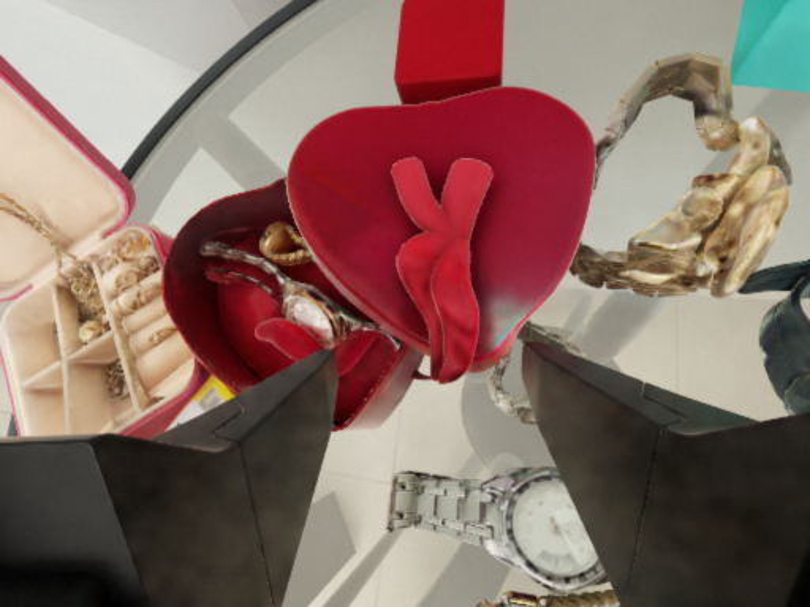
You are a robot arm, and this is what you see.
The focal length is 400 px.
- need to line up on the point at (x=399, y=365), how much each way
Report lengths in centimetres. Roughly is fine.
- You'd go 1 cm left and 3 cm down.
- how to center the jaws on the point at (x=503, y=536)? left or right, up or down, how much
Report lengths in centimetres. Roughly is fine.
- 3 cm right and 9 cm down.
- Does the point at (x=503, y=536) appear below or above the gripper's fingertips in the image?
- In the image, the point at (x=503, y=536) is below the gripper's fingertips.
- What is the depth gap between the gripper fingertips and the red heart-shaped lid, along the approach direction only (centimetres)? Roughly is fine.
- About 5 cm.
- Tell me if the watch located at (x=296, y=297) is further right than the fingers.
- No.
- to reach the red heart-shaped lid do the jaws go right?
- Yes.
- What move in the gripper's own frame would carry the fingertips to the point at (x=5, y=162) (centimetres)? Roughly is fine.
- About 22 cm left, 5 cm up and 13 cm forward.
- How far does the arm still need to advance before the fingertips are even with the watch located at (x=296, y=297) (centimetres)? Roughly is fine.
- About 8 cm.
